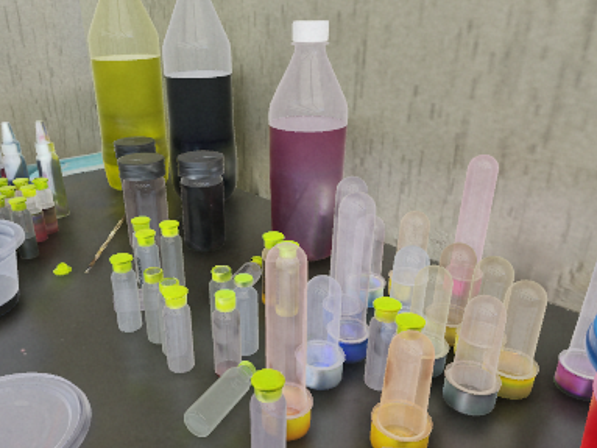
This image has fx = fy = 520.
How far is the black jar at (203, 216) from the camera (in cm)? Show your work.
Physical size ≈ 7.2 cm
Edges: (202, 179), (204, 251)
Size in the image = sqrt((204 - 202)^2 + (251 - 179)^2) = 72 px
Depth = focal length * physical size / size in the image = 520 * 7.2 / 72 = 52.0 cm
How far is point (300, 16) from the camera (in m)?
0.542
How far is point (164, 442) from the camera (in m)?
0.298
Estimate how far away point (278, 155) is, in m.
0.460
